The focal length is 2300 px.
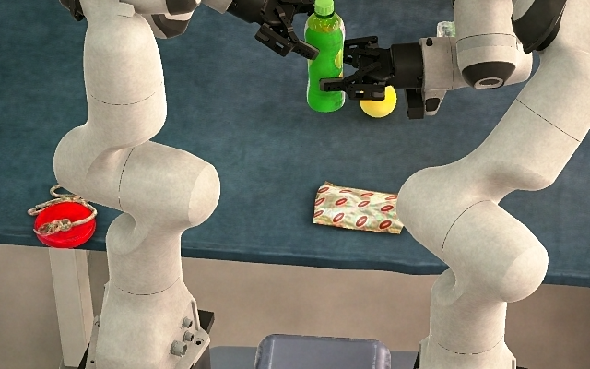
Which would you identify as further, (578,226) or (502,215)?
(578,226)

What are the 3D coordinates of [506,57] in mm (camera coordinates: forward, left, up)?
(3636, -335, 201)

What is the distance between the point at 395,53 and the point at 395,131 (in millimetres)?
236

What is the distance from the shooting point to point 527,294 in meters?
3.199

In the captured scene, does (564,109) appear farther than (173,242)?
No

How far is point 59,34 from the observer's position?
13.587 feet

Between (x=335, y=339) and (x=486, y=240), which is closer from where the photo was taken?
(x=486, y=240)

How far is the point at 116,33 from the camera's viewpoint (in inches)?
123.33

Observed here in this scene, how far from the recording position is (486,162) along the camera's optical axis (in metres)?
3.208

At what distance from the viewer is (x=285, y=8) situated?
12.095 ft

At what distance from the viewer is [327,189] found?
3.808m

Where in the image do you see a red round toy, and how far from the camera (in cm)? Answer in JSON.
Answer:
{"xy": [68, 222], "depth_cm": 374.5}

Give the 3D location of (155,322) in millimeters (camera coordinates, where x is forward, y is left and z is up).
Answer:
(3467, 211, -208)

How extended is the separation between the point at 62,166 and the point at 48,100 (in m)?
0.681

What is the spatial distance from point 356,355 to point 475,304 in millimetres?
332

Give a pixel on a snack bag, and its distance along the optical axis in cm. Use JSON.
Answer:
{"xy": [379, 212], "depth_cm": 375.3}

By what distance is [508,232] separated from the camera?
3182 millimetres

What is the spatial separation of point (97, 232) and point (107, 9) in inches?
27.17

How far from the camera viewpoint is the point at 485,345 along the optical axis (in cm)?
334.5
